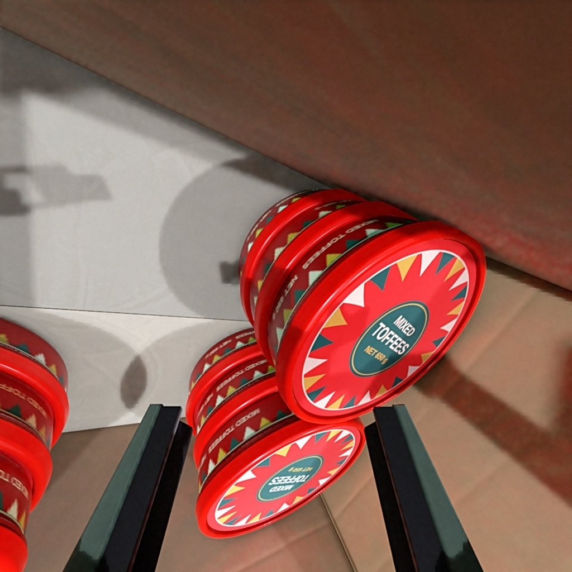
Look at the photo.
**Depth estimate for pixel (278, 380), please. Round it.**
22 centimeters.

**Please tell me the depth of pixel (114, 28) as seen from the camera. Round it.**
8 centimeters.

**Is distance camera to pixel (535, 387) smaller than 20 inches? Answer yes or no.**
Yes.

